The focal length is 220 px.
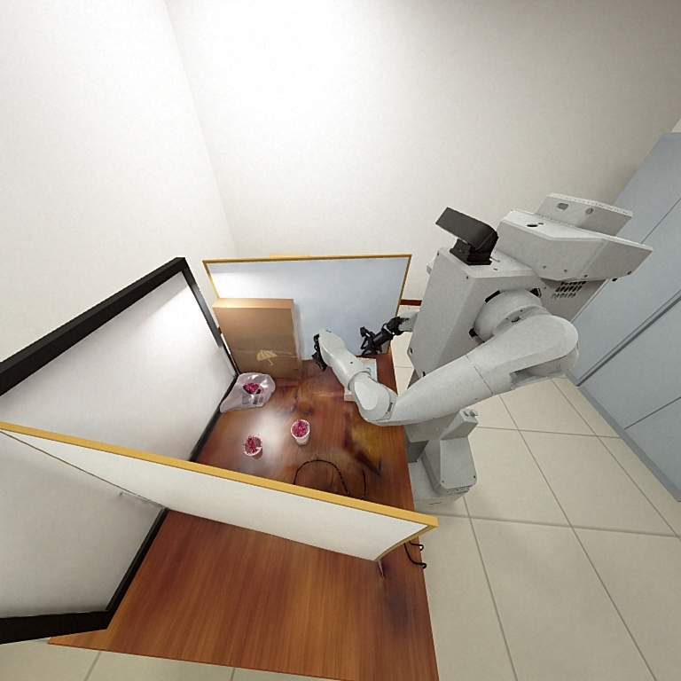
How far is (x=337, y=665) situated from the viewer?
1.761ft

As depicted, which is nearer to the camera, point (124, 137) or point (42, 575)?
point (42, 575)

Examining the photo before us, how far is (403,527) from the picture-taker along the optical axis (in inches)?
12.25

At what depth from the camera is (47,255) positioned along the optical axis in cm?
109.8

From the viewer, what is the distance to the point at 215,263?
857 millimetres

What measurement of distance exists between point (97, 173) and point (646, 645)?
12.032 ft

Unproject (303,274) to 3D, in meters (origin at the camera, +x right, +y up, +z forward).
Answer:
(-0.154, 0.276, 0.933)

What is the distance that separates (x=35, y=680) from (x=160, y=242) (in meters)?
2.316

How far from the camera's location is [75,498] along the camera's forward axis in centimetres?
49.9

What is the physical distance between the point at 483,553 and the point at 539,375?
1.371 metres

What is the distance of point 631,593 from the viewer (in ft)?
3.735

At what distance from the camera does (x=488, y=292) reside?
54.3 centimetres

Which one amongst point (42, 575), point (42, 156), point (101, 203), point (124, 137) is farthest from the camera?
point (124, 137)

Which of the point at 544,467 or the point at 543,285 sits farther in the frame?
the point at 544,467

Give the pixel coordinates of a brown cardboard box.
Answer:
(263, 321)

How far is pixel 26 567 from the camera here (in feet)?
1.399

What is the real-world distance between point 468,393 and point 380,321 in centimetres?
68.5

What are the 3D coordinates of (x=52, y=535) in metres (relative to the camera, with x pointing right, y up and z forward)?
(-0.596, -0.403, 0.463)
